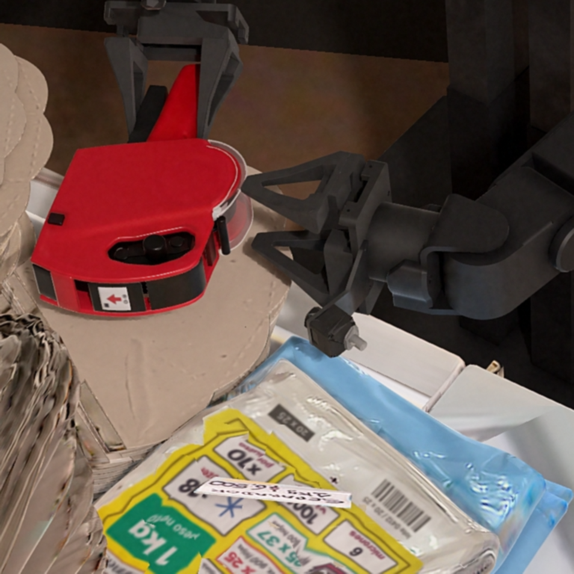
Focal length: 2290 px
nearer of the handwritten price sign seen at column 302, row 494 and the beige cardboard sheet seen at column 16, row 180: handwritten price sign
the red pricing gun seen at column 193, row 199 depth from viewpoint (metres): 1.67
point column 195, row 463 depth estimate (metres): 1.64
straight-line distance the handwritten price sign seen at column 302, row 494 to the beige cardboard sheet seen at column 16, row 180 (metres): 0.48
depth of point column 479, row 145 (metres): 2.23
